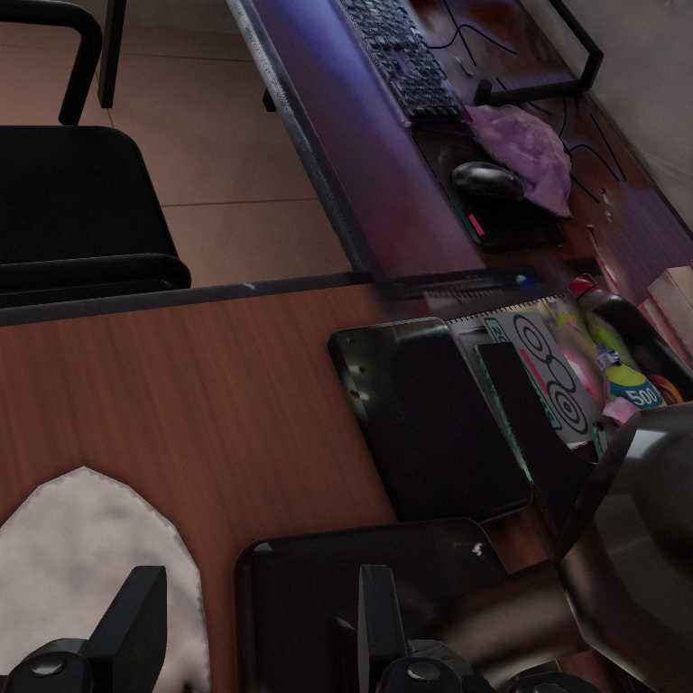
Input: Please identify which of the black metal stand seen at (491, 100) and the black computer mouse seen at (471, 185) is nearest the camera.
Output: The nearer one is the black computer mouse.
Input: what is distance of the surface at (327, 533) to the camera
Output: The depth is 65.9 centimetres.
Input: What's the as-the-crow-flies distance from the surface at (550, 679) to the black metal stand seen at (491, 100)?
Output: Best guess: 121.1 centimetres.
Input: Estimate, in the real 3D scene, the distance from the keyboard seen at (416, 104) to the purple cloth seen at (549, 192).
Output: Somewhere around 24.8 centimetres.
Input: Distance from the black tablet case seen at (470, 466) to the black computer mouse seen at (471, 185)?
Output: Roughly 45.8 centimetres in a straight line.
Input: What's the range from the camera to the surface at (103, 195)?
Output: About 134.0 centimetres.
